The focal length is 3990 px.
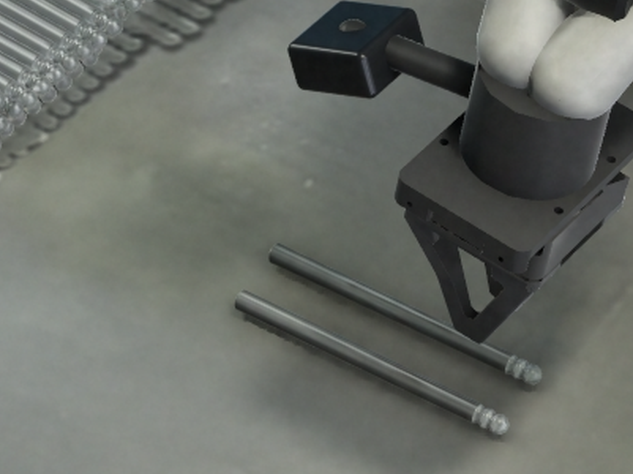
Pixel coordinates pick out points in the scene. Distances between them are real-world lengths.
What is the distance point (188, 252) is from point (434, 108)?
0.469ft

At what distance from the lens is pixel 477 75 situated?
1.605 meters

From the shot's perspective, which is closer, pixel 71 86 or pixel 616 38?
pixel 616 38

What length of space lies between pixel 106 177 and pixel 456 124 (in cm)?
27.8

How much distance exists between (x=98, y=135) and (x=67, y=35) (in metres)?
0.056

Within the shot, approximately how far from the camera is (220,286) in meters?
1.828

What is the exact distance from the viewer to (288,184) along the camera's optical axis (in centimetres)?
186.8

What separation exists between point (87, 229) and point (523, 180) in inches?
12.06

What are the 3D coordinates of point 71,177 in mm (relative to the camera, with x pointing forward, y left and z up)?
(1877, 115, 28)

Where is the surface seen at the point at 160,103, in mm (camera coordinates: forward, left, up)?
(1906, 75, 64)

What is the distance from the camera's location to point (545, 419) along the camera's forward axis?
177.0 cm

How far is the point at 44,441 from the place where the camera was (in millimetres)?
1766

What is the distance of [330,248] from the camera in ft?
6.041

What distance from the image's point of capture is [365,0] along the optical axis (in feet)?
6.363

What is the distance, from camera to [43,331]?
1.813 metres

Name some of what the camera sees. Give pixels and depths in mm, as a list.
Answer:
- metallic rod (365, 357): 1783 mm

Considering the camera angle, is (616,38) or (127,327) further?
(127,327)

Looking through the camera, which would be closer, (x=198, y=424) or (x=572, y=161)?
(x=572, y=161)
